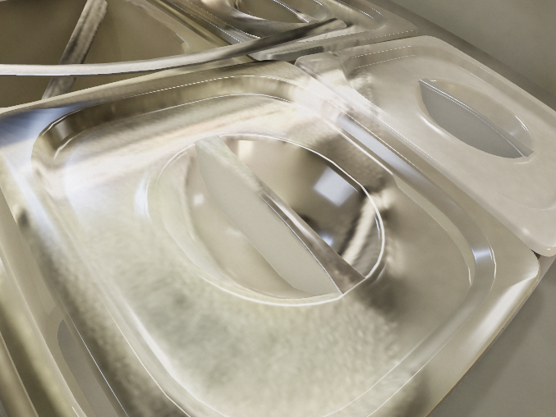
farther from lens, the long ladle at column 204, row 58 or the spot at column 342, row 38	The spot at column 342, row 38
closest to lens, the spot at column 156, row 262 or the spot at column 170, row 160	The spot at column 156, row 262
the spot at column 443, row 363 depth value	4.8 inches
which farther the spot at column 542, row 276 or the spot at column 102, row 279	The spot at column 542, row 276
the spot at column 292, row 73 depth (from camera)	8.9 inches
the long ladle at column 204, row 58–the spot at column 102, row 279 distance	5.5 inches
